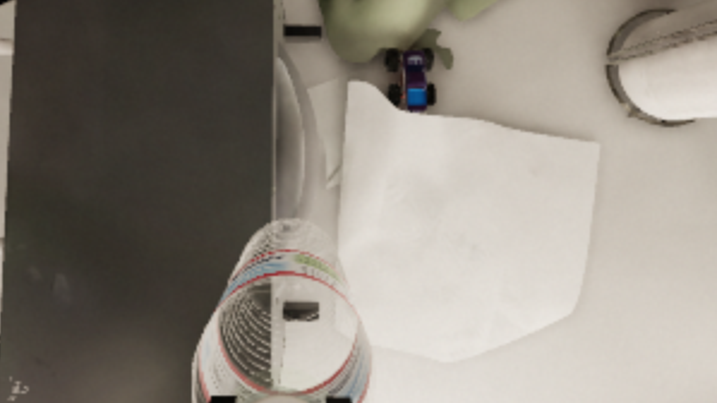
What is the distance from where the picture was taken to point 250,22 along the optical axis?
321mm

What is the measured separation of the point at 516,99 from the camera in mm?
559

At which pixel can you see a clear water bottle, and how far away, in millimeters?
(255, 329), 147 millimeters

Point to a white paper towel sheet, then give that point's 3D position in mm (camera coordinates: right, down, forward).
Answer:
(413,231), at (57, 27, 557)

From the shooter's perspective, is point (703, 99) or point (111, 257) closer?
point (111, 257)

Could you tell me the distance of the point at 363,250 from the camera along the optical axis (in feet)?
1.83

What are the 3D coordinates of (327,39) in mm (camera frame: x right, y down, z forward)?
(-41, -198, 527)

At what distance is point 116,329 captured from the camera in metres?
0.34

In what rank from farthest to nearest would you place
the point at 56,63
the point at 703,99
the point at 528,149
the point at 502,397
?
the point at 502,397, the point at 528,149, the point at 703,99, the point at 56,63

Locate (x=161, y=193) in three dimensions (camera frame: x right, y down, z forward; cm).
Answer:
(-14.8, -0.8, 32.8)

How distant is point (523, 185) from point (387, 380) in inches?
10.67

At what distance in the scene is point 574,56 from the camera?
1.838ft

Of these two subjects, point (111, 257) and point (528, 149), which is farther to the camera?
point (528, 149)

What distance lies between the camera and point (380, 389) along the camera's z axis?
57.8 centimetres

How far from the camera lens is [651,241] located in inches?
23.33

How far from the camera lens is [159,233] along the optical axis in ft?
1.09

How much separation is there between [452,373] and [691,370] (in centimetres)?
26.8

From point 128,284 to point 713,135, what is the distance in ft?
2.12

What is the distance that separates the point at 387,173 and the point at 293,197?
16.7 centimetres

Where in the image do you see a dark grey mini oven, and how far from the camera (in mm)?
[111, 61], 313 mm
